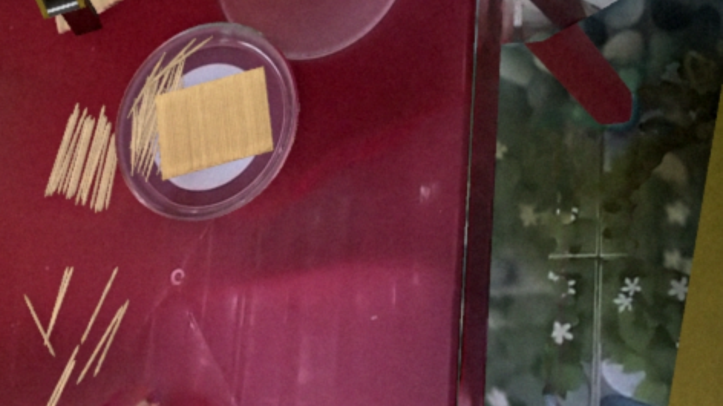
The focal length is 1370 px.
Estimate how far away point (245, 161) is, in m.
0.963
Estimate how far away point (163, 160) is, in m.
0.988
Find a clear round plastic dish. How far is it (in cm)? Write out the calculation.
Location: (225, 189)
Opposite edges: (160, 214), (253, 29)
Apparent size = sqrt((253 - 160)**2 + (214 - 29)**2) = 207 px
Real size ~ 14.8 cm
Depth = focal length * real size / apparent size = 1370 * 14.8 / 207 = 98.0 cm
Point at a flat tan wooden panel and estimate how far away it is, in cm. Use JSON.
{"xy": [229, 130], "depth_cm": 97.1}
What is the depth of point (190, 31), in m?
1.004
